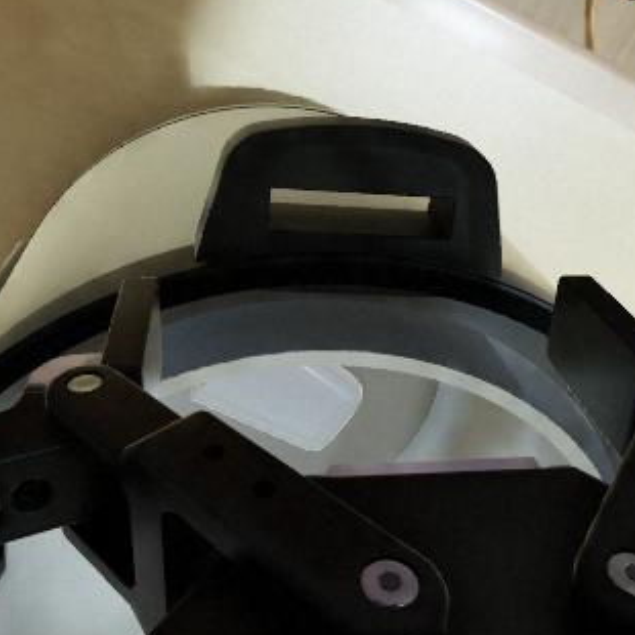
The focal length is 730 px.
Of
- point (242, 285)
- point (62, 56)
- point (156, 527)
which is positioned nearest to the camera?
point (156, 527)

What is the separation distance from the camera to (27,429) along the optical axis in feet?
0.359

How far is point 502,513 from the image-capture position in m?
0.094

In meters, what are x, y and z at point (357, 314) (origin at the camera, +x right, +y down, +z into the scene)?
(0.012, -0.001, 0.230)

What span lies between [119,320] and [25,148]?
29.2cm

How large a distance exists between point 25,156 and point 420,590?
1.218 feet

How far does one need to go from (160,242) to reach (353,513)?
0.141m

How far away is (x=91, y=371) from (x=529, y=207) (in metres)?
0.369

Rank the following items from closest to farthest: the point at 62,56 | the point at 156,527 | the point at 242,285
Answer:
1. the point at 156,527
2. the point at 242,285
3. the point at 62,56

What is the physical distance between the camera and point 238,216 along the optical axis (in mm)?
180

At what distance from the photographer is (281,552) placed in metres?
0.078

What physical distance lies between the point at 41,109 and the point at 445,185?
0.894ft

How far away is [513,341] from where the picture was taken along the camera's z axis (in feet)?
0.737

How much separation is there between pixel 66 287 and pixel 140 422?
11.7 cm

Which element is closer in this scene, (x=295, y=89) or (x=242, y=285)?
(x=242, y=285)

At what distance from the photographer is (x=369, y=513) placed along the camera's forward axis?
0.093 metres

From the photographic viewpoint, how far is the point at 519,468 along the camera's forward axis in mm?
104

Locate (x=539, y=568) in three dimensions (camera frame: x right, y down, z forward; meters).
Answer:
(0.025, 0.028, 0.087)

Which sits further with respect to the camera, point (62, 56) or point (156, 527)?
point (62, 56)

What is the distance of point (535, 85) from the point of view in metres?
0.401

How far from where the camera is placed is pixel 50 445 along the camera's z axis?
0.107m

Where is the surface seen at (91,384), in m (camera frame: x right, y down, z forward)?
(-0.033, 0.010, 0.110)
